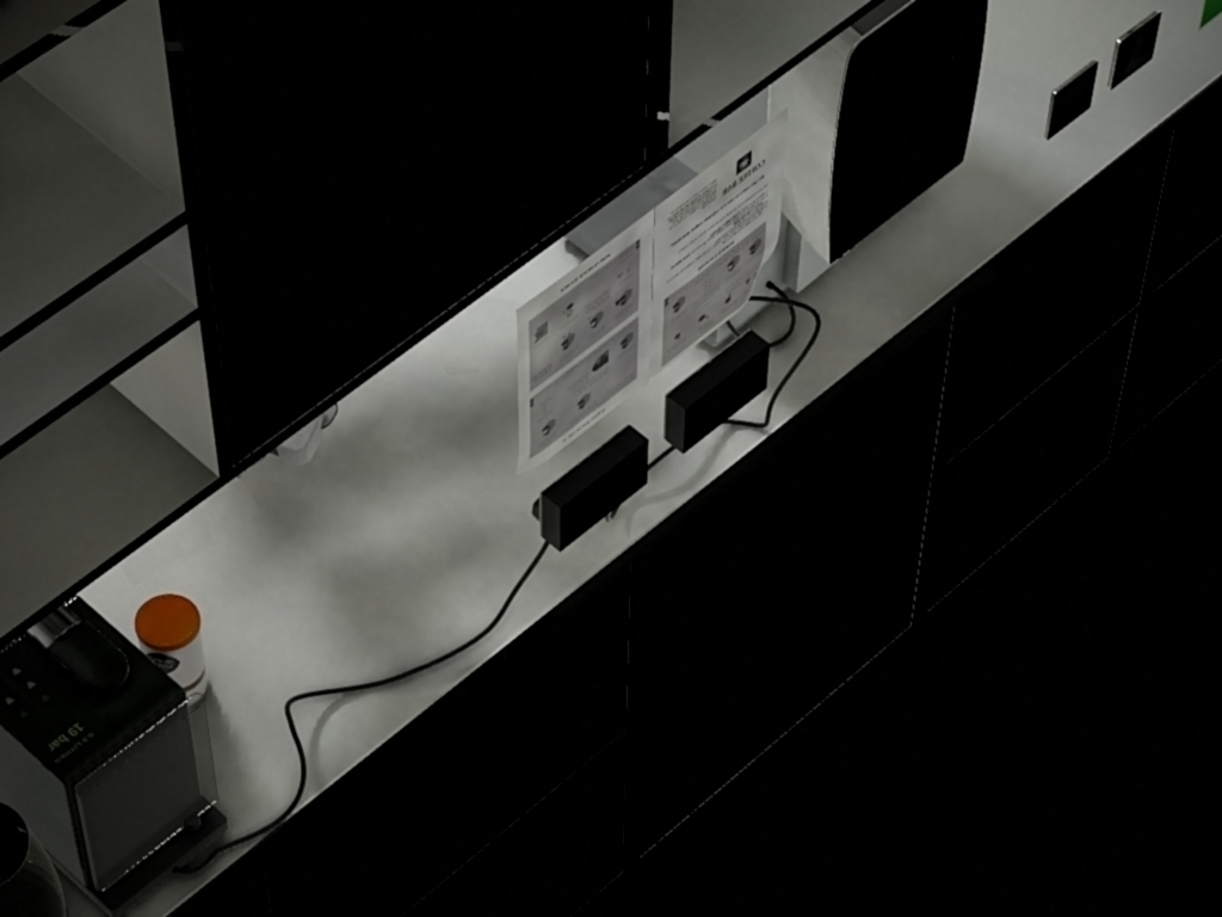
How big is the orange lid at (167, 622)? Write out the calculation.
Real span ≈ 7.7 cm
Edge pixels: (135, 622), (201, 622)
Span in pixels = 201 - 135 = 66 px
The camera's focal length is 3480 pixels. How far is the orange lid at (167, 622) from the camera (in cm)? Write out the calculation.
Depth = focal length * real span / span in pixels = 3480 * 7.7 / 66 = 406.0 cm
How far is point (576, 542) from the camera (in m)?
4.250
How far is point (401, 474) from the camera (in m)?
4.312
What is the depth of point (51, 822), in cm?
386.7
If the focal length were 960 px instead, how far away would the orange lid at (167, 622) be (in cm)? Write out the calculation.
Depth = focal length * real span / span in pixels = 960 * 7.7 / 66 = 112.0 cm
